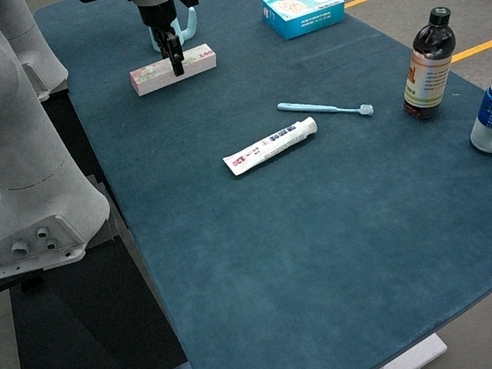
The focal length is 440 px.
The depth of the light blue toothbrush is 891 millimeters.
The physical length of the dark brown bottle @ (x=434, y=59) comes to roughly 169 millimeters.
In real life, the white toothpaste tube @ (x=237, y=161) is about 156 millimeters long.
As the crow flies, the white toothpaste tube @ (x=237, y=161) to the light blue toothbrush @ (x=294, y=107) is 183 millimeters.
